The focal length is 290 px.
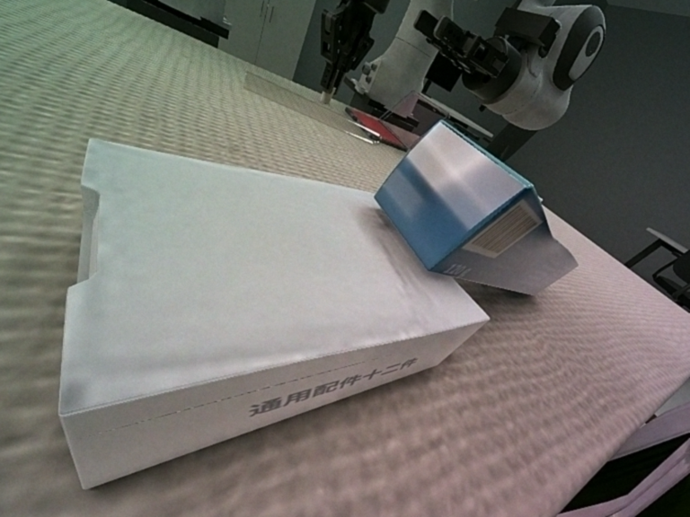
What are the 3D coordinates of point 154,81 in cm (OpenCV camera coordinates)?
(-16.7, -15.6, 25.2)

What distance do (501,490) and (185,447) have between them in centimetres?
11.5

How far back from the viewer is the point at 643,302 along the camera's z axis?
43.4 cm

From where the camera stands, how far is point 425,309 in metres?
0.104

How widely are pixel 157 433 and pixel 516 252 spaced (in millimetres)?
159

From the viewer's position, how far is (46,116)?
155 millimetres

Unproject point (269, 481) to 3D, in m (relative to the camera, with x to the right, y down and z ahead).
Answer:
(-0.021, 0.064, 0.081)

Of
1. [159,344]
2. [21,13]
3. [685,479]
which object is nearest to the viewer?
[159,344]

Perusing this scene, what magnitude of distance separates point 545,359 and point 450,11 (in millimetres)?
765

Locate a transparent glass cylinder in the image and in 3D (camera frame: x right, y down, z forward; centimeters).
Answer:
(280, 95), at (-7.9, -20.1, 35.3)

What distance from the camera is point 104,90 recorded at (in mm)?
202

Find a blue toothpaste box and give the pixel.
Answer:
(450, 235)

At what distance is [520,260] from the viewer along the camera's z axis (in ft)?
0.528

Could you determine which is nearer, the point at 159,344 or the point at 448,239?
the point at 159,344

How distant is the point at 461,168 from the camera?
11.6 cm

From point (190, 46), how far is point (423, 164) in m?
0.438

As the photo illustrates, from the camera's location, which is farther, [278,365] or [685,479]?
[685,479]

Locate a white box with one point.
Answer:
(217, 278)

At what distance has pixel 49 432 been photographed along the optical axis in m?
0.070

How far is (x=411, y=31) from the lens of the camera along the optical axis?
660 millimetres
